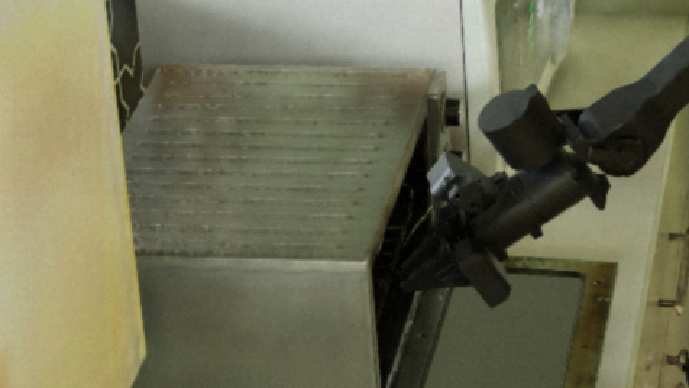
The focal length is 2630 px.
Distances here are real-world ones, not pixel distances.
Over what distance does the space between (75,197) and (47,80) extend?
0.336ft

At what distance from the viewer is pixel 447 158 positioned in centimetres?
253.8

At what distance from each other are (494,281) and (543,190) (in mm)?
106

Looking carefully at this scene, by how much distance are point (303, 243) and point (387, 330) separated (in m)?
0.241

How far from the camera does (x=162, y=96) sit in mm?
2742

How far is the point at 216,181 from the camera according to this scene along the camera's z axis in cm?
256.2

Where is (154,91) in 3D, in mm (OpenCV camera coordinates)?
(-199, -107, 2753)

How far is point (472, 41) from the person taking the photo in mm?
2829

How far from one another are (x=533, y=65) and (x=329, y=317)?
738 millimetres

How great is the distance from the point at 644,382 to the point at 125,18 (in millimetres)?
769

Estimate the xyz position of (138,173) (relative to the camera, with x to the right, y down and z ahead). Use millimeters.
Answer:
(-203, -21, 2589)

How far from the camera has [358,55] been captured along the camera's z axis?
287.1cm

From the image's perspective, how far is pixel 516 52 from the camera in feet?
9.702

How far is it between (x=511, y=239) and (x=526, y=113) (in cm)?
13.8

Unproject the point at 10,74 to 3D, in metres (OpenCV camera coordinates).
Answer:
(-0.203, -0.073, 1.599)

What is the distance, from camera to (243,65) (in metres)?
2.795

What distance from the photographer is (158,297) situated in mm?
2463

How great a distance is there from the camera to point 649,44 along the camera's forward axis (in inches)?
133.13
